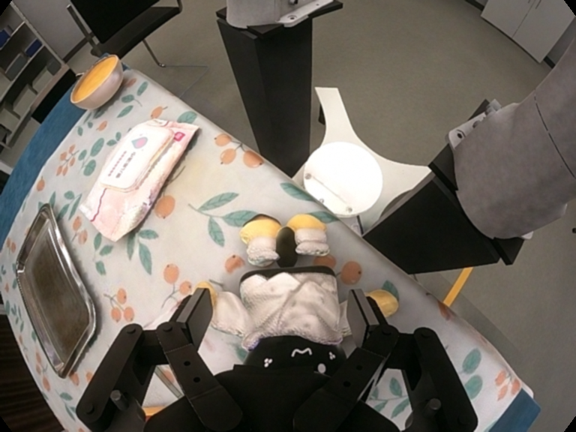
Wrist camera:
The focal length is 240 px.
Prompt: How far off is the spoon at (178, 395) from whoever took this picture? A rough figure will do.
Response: It's about 8 inches away.

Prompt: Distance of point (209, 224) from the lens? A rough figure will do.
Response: I'd say 10 inches.

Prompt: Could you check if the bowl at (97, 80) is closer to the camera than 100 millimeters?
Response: No.

